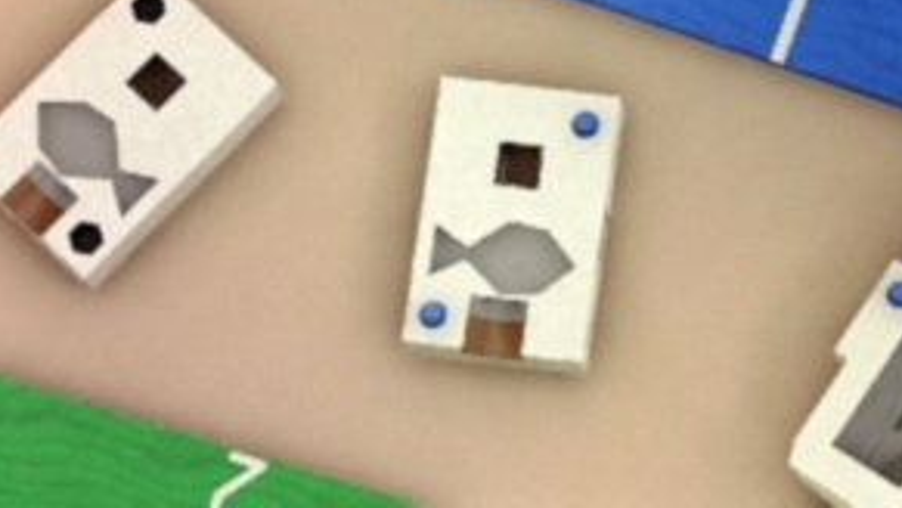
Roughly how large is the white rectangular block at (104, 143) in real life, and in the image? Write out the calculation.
True size ~ 10.1 cm
Edge pixels: (23, 225), (219, 29)
Apparent size = sqrt((219 - 23)**2 + (225 - 29)**2) = 277 px
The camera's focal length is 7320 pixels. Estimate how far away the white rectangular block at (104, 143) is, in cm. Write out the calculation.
Distance = focal length * true size / apparent size = 7320 * 10.1 / 277 = 266.9 cm
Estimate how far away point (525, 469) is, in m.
2.653
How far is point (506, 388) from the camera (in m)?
2.662
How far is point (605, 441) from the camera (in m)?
2.655
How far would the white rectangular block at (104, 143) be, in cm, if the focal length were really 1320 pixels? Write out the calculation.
Distance = focal length * true size / apparent size = 1320 * 10.1 / 277 = 48.1 cm
